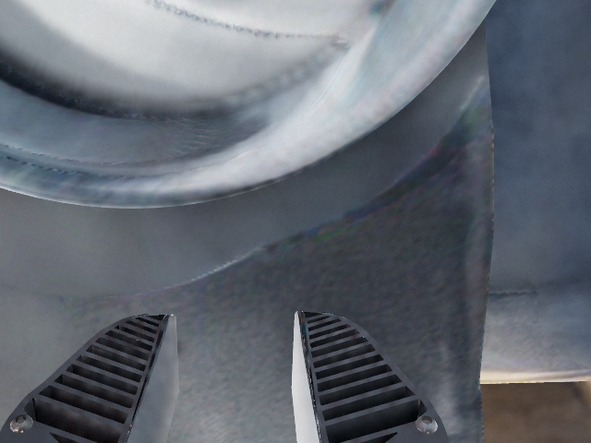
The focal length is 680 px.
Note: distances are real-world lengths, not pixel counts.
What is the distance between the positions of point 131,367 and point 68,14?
0.088 m

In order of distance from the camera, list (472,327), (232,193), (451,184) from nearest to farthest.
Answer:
(232,193) → (451,184) → (472,327)

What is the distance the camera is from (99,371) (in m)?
0.136

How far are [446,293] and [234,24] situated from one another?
100mm

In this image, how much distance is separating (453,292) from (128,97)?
109 millimetres

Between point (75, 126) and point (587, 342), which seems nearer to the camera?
point (75, 126)

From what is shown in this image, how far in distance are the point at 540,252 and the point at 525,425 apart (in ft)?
0.576

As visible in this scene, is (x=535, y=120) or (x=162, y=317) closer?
(x=162, y=317)

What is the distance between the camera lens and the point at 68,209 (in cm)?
19.3

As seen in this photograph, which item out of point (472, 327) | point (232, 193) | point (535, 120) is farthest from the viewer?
point (535, 120)

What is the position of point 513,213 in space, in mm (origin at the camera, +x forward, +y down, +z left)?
(294, -3, -93)

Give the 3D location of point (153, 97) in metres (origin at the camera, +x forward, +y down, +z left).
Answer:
(0.176, -0.032, 0.037)

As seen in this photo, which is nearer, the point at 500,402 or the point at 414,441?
the point at 414,441

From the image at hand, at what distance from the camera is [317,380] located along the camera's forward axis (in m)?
0.135

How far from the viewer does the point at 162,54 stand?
171mm

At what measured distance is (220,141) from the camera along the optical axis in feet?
0.514

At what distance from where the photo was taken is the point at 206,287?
20.5cm

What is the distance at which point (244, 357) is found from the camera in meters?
0.217

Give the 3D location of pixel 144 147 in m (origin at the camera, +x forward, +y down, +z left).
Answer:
(0.159, -0.017, 0.035)

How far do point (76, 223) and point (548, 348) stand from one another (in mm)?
234

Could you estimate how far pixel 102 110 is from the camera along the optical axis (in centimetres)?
17.4

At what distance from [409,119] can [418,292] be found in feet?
0.177

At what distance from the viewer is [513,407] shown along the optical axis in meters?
0.447
